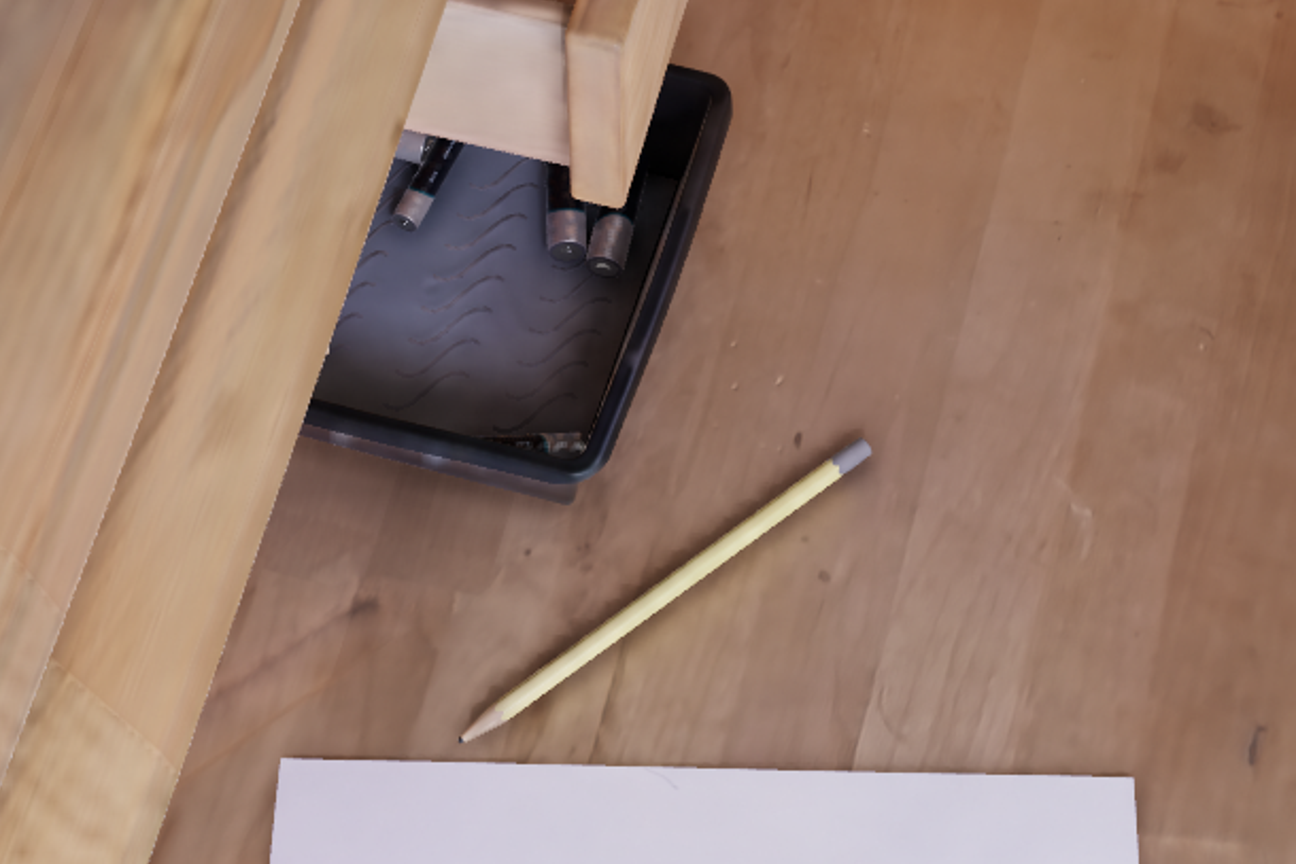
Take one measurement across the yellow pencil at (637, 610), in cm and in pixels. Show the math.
Actual size ≈ 17.6 cm
Edge pixels: (459, 741), (867, 443)
Size in the image = √((867 − 459)² + (741 − 443)²) = 505 px
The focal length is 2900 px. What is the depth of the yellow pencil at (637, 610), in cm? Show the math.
Depth = focal length × actual size ÷ size in the image = 2900 × 17.6 ÷ 505 = 101.1 cm
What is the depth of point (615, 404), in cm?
96.0
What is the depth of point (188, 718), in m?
0.57
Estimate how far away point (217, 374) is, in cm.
59.9
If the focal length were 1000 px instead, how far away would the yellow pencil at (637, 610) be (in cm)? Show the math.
Depth = focal length × actual size ÷ size in the image = 1000 × 17.6 ÷ 505 = 34.9 cm
